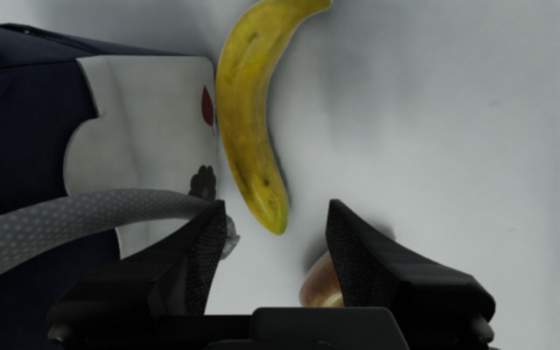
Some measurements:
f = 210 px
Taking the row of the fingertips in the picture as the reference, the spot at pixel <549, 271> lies below it.
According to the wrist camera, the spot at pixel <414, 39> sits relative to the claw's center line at 9.3 cm up.
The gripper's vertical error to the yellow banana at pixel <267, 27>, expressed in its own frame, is 9.9 cm up.
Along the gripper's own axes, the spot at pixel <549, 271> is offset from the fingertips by 21.0 cm to the right, 6.6 cm down and 1.7 cm forward.
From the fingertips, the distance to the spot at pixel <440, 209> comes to 14.2 cm.
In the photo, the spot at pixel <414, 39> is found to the right of the gripper.
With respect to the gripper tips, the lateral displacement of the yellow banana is 0.5 cm to the left.
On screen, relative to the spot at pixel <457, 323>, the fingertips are higher.
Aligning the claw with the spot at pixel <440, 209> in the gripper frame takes 13.3 cm to the right and 2.7 cm down.
